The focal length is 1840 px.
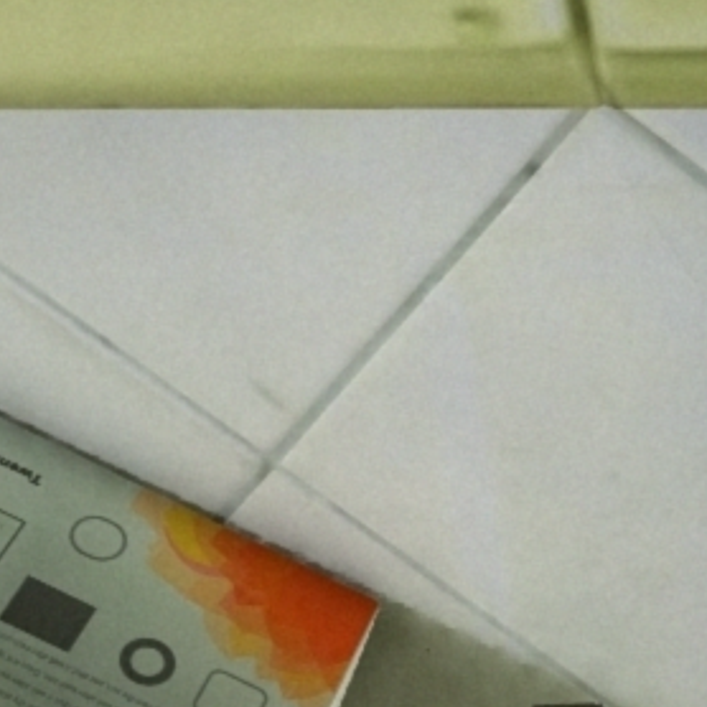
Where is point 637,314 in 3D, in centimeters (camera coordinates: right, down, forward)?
(4.4, -0.6, 28.0)

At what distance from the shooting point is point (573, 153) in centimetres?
26.6

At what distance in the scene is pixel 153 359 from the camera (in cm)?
33.3

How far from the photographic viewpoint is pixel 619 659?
33.4 centimetres

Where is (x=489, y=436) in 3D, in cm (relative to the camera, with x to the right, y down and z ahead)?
(2.3, 1.4, 31.0)

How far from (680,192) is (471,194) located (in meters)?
0.033

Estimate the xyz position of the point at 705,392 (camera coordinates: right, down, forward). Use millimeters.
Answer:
(55, 6, 285)

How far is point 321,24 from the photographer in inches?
10.40

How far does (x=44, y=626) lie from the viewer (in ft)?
1.081

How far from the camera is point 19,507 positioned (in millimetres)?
346

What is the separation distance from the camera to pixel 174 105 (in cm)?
28.7

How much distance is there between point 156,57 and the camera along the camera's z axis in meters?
0.281

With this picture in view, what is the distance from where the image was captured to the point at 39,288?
1.093 feet
